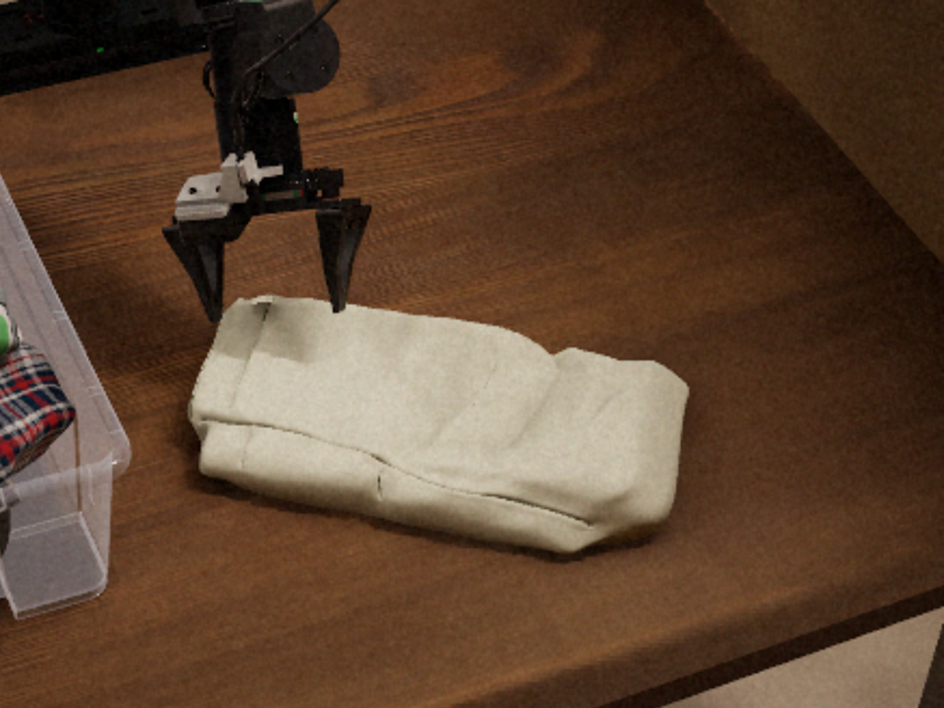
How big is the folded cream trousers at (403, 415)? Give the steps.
Physical size ~ 34.8 cm
Endpoints: (199, 374), (677, 472)
Apparent size = sqrt((677 - 199)**2 + (472 - 374)**2) = 488 px
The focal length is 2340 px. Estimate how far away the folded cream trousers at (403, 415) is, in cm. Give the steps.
Distance from the camera = focal length * physical size / apparent size = 2340 * 34.8 / 488 = 166.9 cm
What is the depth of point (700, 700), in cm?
247.7
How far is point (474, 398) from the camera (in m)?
1.673
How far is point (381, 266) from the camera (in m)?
1.831
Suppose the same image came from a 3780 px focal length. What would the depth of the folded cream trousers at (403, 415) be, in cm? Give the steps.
Distance from the camera = focal length * physical size / apparent size = 3780 * 34.8 / 488 = 269.6 cm
